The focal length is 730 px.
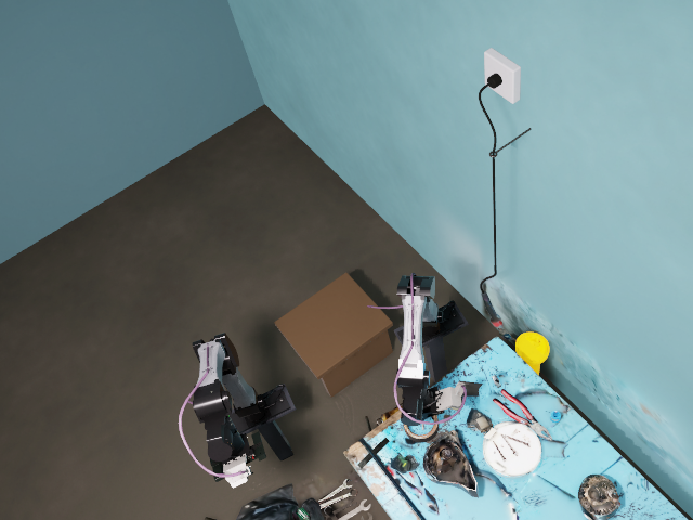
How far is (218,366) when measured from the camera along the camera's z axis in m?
1.862

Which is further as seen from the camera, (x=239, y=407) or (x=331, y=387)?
(x=331, y=387)

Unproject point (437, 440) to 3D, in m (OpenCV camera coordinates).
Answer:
(0.264, 0.521, 2.095)

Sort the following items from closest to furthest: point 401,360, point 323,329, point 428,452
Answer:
1. point 401,360
2. point 428,452
3. point 323,329

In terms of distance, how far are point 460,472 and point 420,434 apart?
16.4cm

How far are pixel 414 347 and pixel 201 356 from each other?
55.6cm

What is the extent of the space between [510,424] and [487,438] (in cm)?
8.9

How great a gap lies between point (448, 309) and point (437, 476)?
56.5cm

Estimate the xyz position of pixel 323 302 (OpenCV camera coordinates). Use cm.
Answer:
(-8.5, 15.7, 267.0)

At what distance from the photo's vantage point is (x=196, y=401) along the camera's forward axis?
174.5cm

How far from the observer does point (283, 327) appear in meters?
2.639

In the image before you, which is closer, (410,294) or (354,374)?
(410,294)

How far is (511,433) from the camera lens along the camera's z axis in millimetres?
2135

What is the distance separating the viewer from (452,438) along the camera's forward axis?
2.101m

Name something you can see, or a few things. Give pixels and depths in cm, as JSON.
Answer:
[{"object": "broken metal housing", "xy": [445, 456], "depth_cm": 200.4}, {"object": "soldering iron", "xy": [487, 303], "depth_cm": 228.1}, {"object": "brown box", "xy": [341, 353], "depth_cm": 253.5}, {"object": "round white tray", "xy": [495, 462], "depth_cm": 209.6}]

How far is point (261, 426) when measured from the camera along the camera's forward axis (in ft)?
7.537

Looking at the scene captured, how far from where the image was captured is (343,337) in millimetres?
2571

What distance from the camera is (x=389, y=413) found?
2.527m
